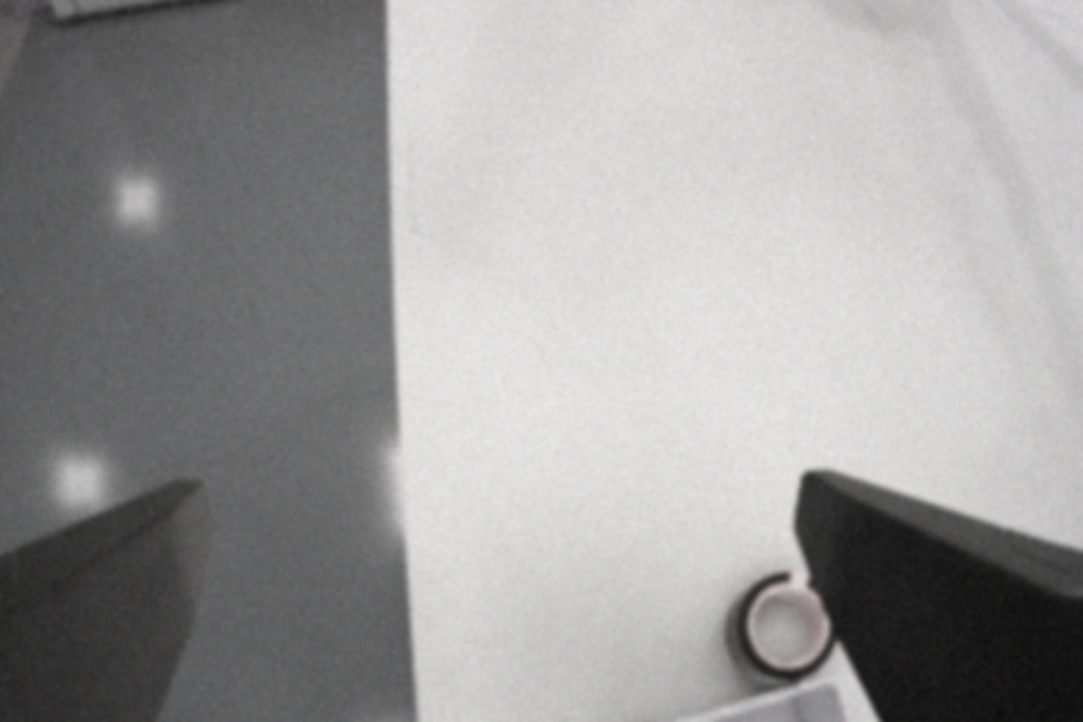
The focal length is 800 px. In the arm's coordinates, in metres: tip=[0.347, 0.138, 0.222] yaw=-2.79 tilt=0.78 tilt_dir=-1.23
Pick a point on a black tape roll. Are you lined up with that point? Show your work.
Black tape roll: at (823, 640)
Spot straight below the gripper: (469, 667)
Error right in the image ~ 0.168 m
Error up in the image ~ -0.002 m
Image right, in the arm's axes = (cos(yaw), sin(yaw)) = (cos(-2.79), sin(-2.79)) = (-0.939, -0.344)
Image up, in the arm's axes = (-sin(yaw), cos(yaw)) = (0.344, -0.939)
Move = error right * image right + error up * image up = 0.168 * (-0.939, -0.344) + (-0.002) * (0.344, -0.939) = (-0.158, -0.056) m
Target = tip + move = (0.347, 0.138) + (-0.158, -0.056) = (0.189, 0.082) m
Distance to move = sqrt((-0.158)**2 + (-0.056)**2) = 0.168 m
Lined up (within 0.02 m)? 0.168 >= 0.02, so no
